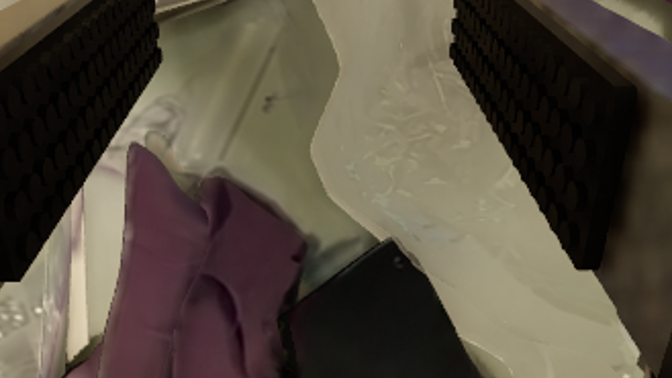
**Question:** Measure how much further back the point at (x=466, y=39) is relative to the point at (x=62, y=58). I need it in metres. Format: JSON
**Answer:** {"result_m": 0.037}

**Question:** Measure how much further back the point at (x=333, y=368) is relative to the point at (x=579, y=240). I need it in metres. Format: JSON
**Answer:** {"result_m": 0.170}

**Question:** Measure how much further back the point at (x=225, y=221) is relative to the point at (x=21, y=170). I need it in metres. Format: JSON
**Answer:** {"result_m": 0.190}

**Question:** What's the 3D distance the point at (x=21, y=170) to the point at (x=333, y=368) in metres? Format: JSON
**Answer:** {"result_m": 0.185}

